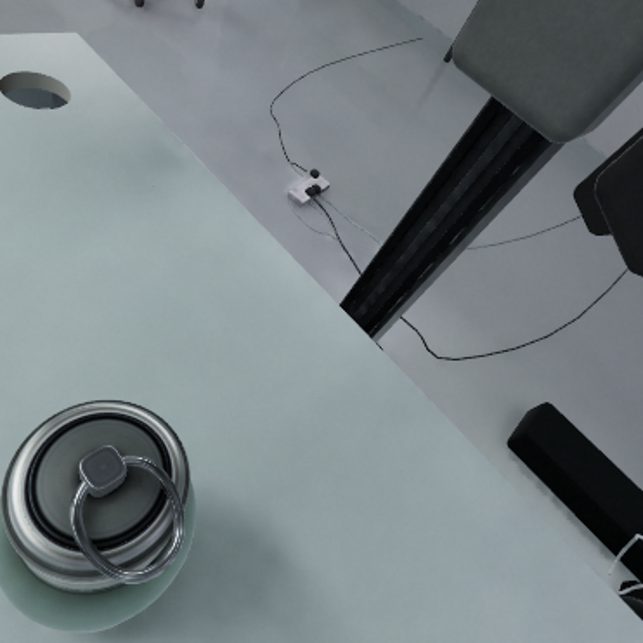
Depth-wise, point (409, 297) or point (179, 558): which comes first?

Point (179, 558)

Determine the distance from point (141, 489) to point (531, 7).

52.9 cm

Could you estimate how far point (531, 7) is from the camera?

44.2 cm

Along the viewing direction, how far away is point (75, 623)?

12.8 cm

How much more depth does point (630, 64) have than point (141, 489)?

30.2 cm

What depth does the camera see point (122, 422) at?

12.5 cm

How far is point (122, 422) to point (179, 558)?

6.1 cm

